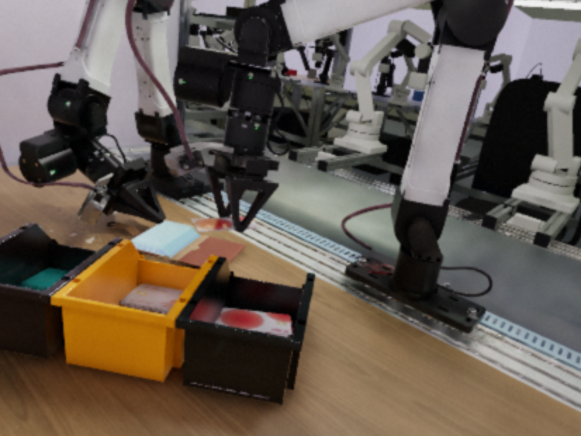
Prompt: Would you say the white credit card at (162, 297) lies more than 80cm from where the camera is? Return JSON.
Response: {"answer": false}

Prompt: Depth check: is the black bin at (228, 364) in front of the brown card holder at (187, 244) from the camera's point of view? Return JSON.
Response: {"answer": true}

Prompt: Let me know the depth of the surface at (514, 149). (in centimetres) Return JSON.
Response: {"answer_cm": 215.7}

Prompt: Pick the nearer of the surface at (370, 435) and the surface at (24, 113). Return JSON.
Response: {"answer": "surface at (370, 435)"}

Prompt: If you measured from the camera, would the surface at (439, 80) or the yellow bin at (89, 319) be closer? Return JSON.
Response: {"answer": "yellow bin at (89, 319)"}

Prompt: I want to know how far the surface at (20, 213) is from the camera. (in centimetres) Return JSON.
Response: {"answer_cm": 77.4}

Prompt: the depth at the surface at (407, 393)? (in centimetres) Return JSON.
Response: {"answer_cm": 48.1}

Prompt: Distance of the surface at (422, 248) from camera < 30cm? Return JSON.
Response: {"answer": false}

